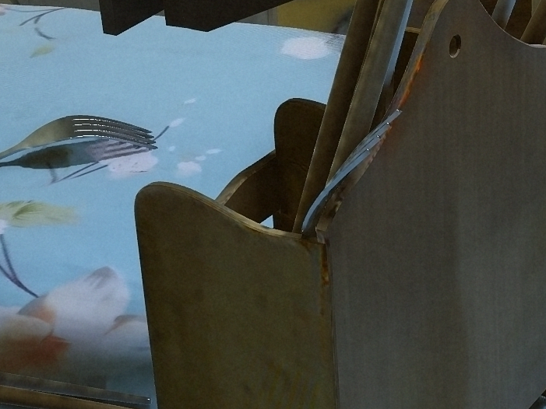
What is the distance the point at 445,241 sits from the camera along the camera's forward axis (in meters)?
0.550

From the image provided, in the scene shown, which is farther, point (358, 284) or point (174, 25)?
point (174, 25)

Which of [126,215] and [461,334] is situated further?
[126,215]

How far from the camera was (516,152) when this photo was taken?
1.896ft

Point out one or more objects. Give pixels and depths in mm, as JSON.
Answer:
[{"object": "silver fork", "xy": [66, 126], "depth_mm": 858}]

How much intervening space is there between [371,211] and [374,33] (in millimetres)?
53

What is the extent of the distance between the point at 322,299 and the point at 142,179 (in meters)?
0.347

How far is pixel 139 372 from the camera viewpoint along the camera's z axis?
2.250 feet

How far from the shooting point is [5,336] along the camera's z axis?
71.7cm

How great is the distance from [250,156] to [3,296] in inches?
6.33

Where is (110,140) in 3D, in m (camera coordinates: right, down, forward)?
(-0.082, -0.033, 0.877)

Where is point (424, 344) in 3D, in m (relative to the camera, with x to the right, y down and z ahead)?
(0.048, 0.045, 0.553)

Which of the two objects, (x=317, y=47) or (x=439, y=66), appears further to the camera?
(x=317, y=47)

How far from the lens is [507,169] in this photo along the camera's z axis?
575 millimetres

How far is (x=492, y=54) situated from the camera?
547 millimetres

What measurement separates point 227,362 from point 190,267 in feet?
0.107

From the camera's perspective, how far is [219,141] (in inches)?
34.05

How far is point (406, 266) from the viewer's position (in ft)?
1.743
